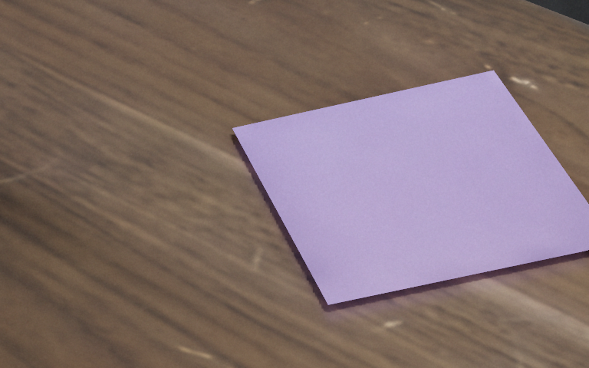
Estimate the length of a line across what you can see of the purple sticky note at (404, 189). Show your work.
True span ~ 7.3 cm
Opposite edges: (280, 217), (555, 157)
Span in the image = sqrt((555 - 280)**2 + (217 - 157)**2) = 281 px
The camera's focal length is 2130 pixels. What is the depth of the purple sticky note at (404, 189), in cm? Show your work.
Depth = focal length * true span / span in the image = 2130 * 7.3 / 281 = 55.3 cm
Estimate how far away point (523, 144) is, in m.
0.549
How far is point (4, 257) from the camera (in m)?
0.523
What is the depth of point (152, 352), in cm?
49.4
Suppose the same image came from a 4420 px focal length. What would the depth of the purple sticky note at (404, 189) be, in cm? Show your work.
Depth = focal length * true span / span in the image = 4420 * 7.3 / 281 = 114.8 cm
